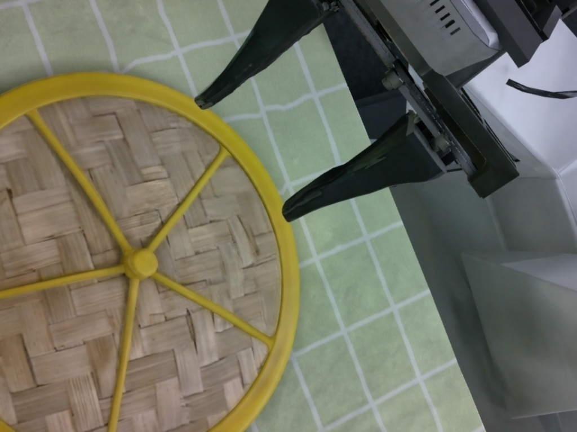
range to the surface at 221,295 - 57 centimetres
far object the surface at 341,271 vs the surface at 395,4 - the surface at 341,271
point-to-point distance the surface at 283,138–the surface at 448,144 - 23 centimetres
